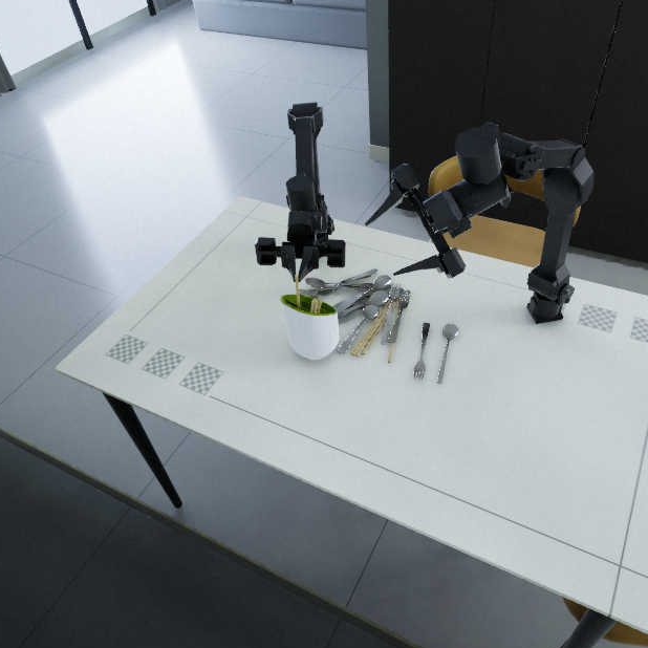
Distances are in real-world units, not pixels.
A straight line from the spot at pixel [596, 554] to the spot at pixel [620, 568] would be 1.6 inches long.
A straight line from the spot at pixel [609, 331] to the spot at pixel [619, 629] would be 24.5 inches long.
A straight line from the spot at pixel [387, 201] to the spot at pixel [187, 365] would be 27.0 inches long.
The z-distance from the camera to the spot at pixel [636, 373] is 47.6 inches.
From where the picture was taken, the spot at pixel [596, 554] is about 37.5 inches away.
